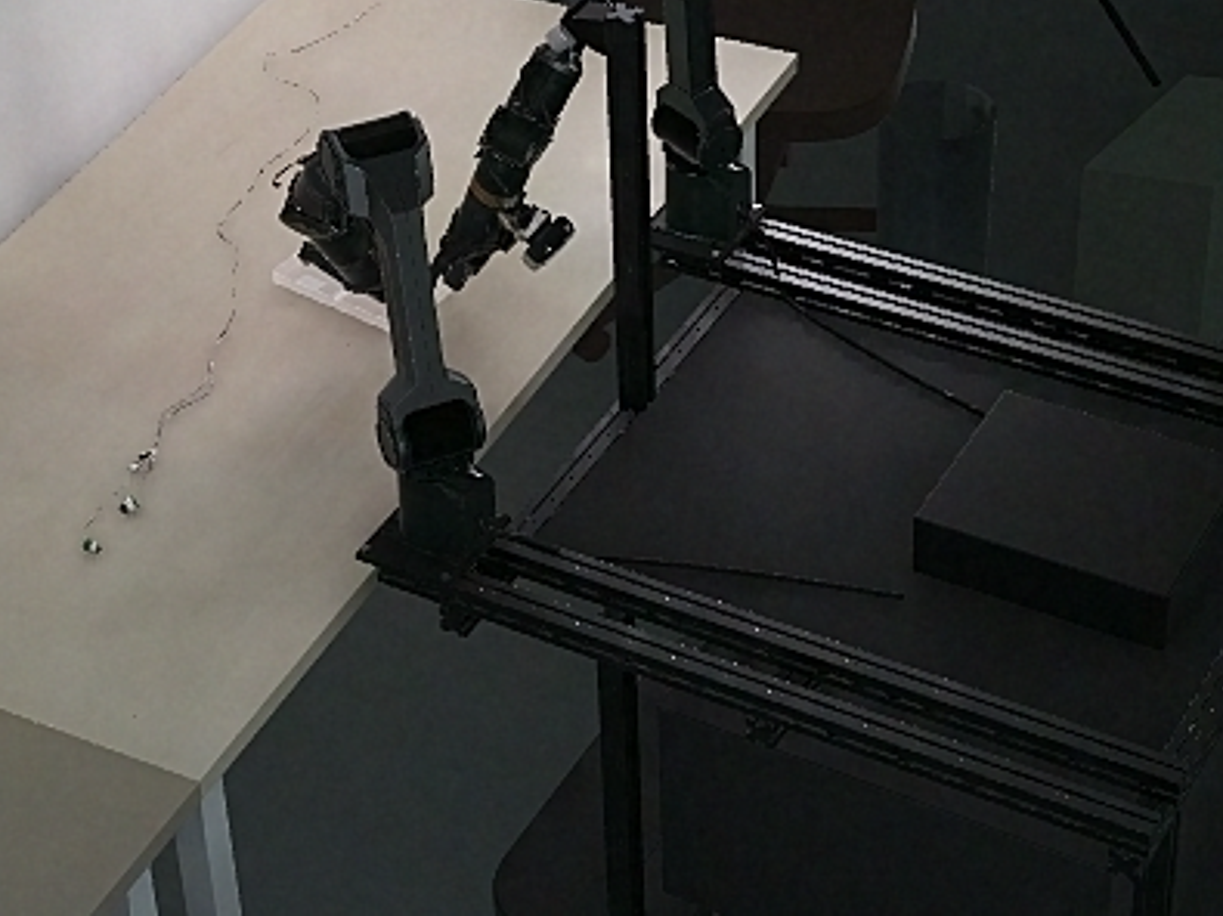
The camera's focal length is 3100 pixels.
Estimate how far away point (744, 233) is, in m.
3.527
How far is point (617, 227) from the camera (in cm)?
320.1
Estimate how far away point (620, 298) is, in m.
3.253
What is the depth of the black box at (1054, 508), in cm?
296.0
